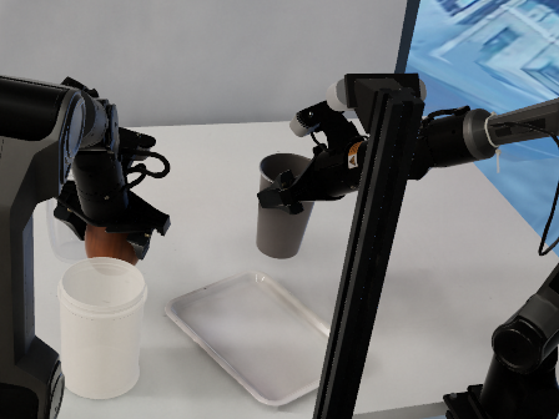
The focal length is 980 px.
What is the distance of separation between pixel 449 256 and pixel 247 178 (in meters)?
0.362

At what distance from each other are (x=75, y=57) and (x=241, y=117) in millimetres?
340

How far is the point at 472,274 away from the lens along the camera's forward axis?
4.896 feet

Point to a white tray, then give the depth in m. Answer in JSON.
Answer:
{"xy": [287, 343], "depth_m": 1.298}

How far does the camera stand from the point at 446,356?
4.338 feet

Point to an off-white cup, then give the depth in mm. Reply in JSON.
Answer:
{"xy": [114, 318], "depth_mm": 1102}

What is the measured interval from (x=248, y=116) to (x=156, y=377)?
2.519 ft

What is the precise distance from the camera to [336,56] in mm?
1852

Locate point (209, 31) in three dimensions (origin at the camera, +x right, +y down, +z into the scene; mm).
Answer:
(-125, -316, 1744)

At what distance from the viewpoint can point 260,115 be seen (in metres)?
1.879

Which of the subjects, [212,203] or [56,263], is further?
[212,203]

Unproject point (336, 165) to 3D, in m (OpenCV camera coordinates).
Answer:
(0.070, -0.054, 1.203)

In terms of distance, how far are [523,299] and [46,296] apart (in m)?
0.690

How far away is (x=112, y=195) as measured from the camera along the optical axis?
45.07 inches

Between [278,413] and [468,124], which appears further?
[278,413]

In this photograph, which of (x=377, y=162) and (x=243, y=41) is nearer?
(x=377, y=162)

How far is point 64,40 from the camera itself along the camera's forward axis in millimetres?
1674

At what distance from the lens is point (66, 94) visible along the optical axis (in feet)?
2.650

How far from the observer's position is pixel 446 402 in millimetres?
1228
